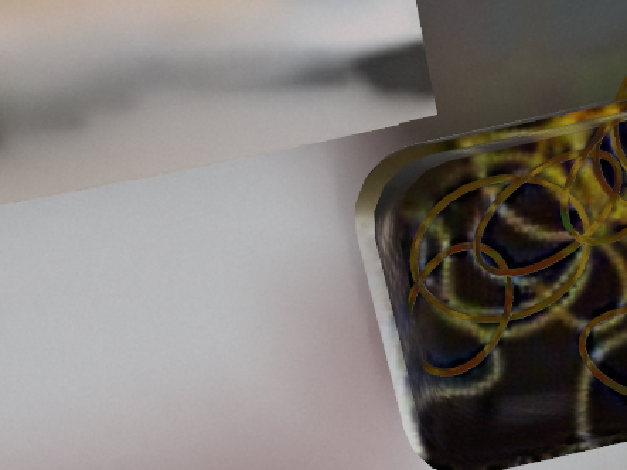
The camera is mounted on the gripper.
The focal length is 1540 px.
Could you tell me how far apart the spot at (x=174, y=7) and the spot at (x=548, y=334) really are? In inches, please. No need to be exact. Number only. 4
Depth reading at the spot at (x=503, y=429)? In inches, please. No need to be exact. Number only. 11
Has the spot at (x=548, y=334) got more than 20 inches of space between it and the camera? nope
